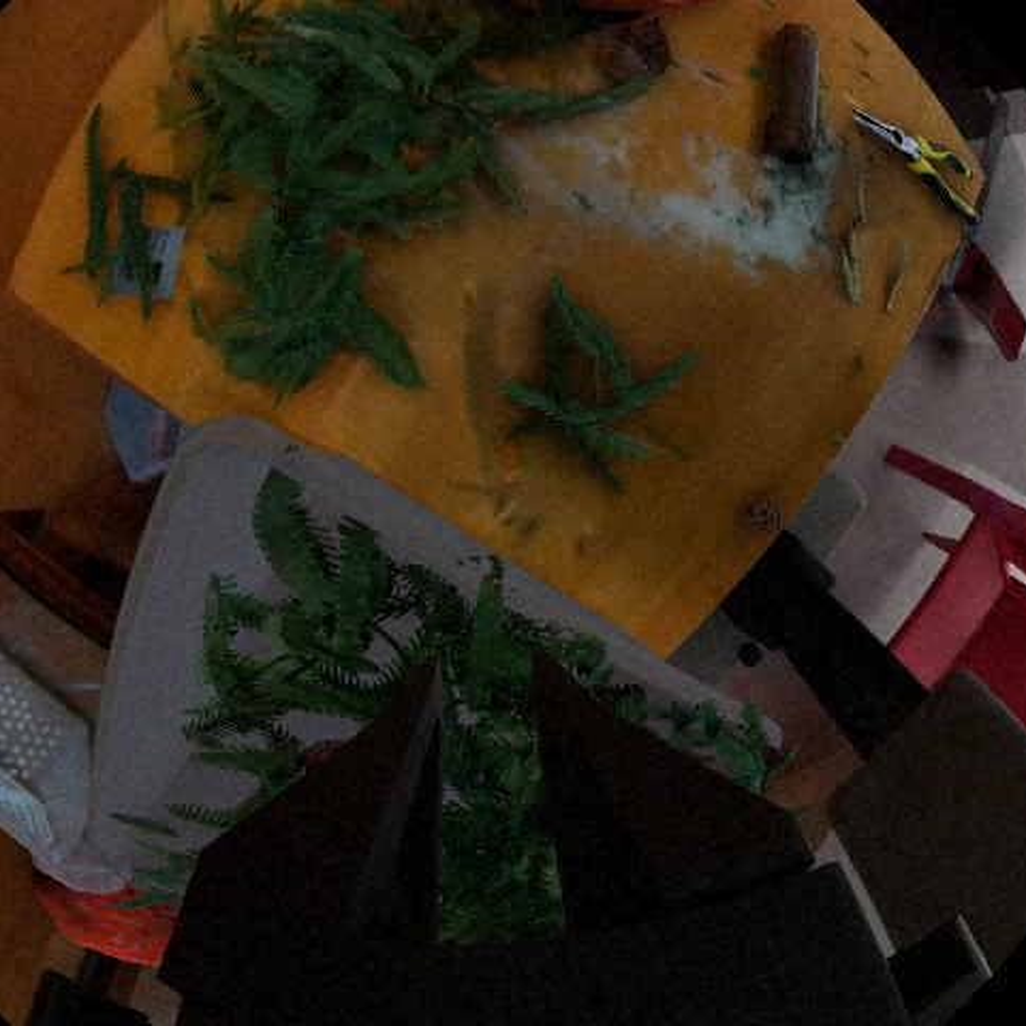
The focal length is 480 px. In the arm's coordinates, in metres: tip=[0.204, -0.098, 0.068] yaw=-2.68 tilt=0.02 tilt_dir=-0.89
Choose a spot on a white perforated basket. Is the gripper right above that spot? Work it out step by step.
White perforated basket: pixel (28, 757)
Going straight down, the gripper lands at: (484, 616)
Error right in the picture ≈ -0.403 m
Error up in the picture ≈ -0.190 m
Picture right, in the arm's axes = (cos(yaw), sin(yaw)) = (cos(-2.68), sin(-2.68)) = (-0.895, -0.445)
Picture up, in the arm's axes = (-sin(yaw), cos(yaw)) = (0.445, -0.895)
Move = error right × picture right + error up × picture up = -0.403 × (-0.895, -0.445) + (-0.190) × (0.445, -0.895) = (0.276, 0.349) m
New position = tip + move = (0.204, -0.098) + (0.276, 0.349) = (0.480, 0.251) m
Distance to move = √(0.276² + 0.349²) = 0.445 m
Lined up (within 0.02 m)? 0.445 ≥ 0.02, so no
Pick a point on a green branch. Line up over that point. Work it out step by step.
Green branch: pixel (377, 56)
Going straight down, the gripper lands at: (484, 616)
Error right in the picture ≈ -0.032 m
Error up in the picture ≈ 0.209 m
Picture right, in the arm's axes = (cos(yaw), sin(yaw)) = (cos(-2.68), sin(-2.68)) = (-0.895, -0.445)
Picture up, in the arm's axes = (-sin(yaw), cos(yaw)) = (0.445, -0.895)
Move = error right × picture right + error up × picture up = -0.032 × (-0.895, -0.445) + 0.209 × (0.445, -0.895) = (0.122, -0.173) m
New position = tip + move = (0.204, -0.098) + (0.122, -0.173) = (0.326, -0.271) m
Distance to move = √(0.122² + (-0.173)²) = 0.212 m
Lined up already (within 0.02 m)? 0.212 ≥ 0.02, so no
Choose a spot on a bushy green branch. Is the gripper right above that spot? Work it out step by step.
Bushy green branch: pixel (349, 317)
Going straight down, the gripper lands at: (484, 616)
Error right in the picture ≈ -0.061 m
Error up in the picture ≈ 0.088 m
Picture right, in the arm's axes = (cos(yaw), sin(yaw)) = (cos(-2.68), sin(-2.68)) = (-0.895, -0.445)
Picture up, in the arm's axes = (-sin(yaw), cos(yaw)) = (0.445, -0.895)
Move = error right × picture right + error up × picture up = -0.061 × (-0.895, -0.445) + 0.088 × (0.445, -0.895) = (0.094, -0.052) m
New position = tip + move = (0.204, -0.098) + (0.094, -0.052) = (0.298, -0.150) m
Distance to move = √(0.094² + (-0.052)²) = 0.107 m
Lined up (within 0.02 m)? 0.107 ≥ 0.02, so no
